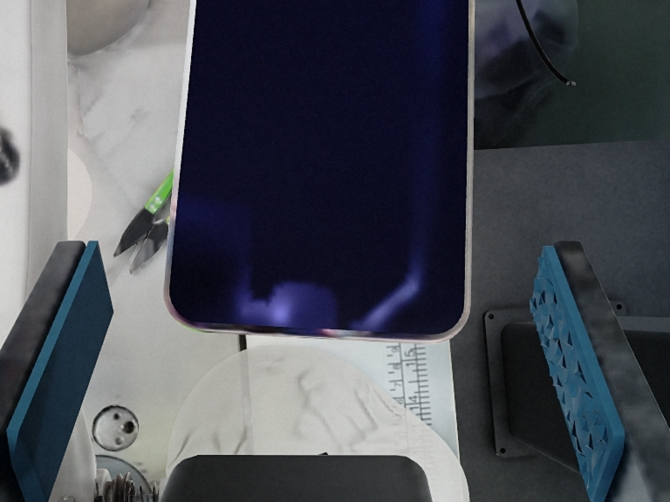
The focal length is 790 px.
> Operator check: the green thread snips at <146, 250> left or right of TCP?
Left
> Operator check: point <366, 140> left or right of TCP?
Right
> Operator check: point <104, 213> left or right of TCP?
Left
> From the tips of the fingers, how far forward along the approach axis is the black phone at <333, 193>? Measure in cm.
Around 3.3 cm
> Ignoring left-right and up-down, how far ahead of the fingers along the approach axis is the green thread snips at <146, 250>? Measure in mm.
Around 229 mm
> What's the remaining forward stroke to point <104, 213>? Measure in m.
Around 0.239 m
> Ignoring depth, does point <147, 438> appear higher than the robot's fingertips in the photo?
No
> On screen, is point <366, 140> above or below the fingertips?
Above
